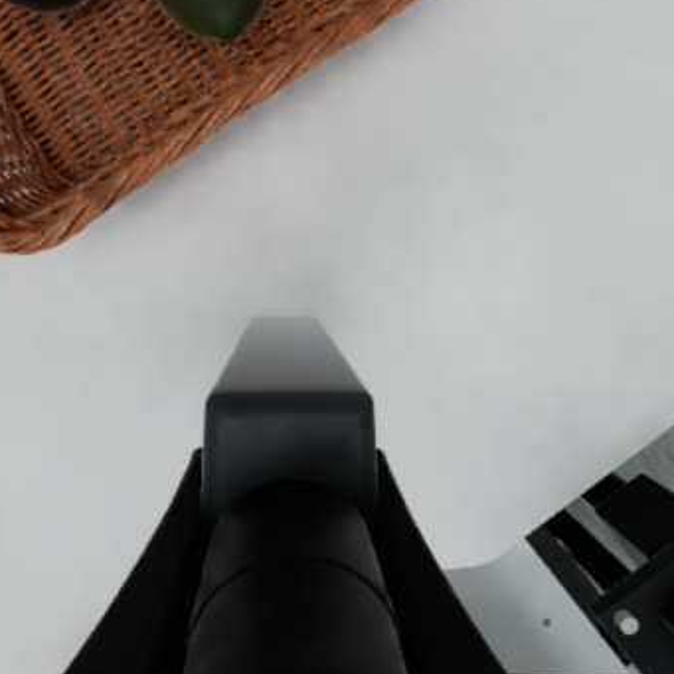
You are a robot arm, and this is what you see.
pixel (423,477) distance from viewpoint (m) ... 0.270
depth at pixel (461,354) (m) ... 0.254
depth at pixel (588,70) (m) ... 0.222
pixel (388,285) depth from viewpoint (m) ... 0.238
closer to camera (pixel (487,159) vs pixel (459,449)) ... pixel (487,159)
